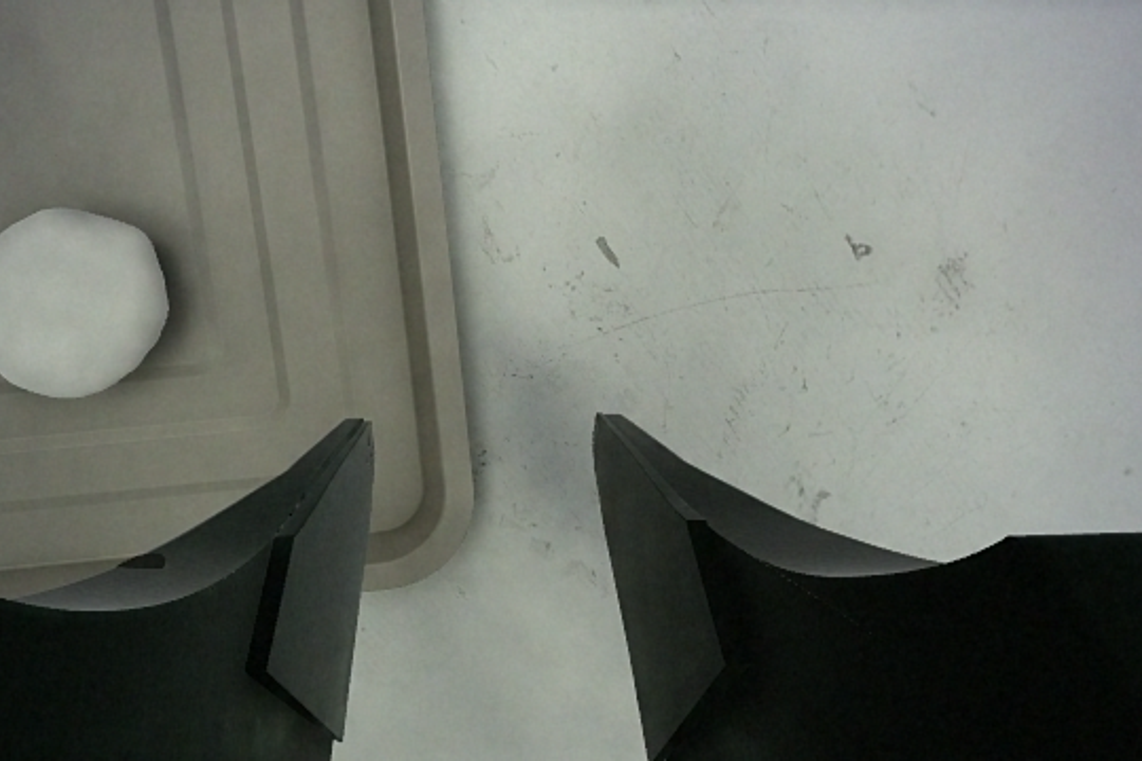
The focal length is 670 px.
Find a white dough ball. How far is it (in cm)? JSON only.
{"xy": [85, 330], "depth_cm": 20.5}
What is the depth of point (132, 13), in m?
0.22
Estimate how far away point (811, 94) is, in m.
0.24
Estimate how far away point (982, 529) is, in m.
0.27
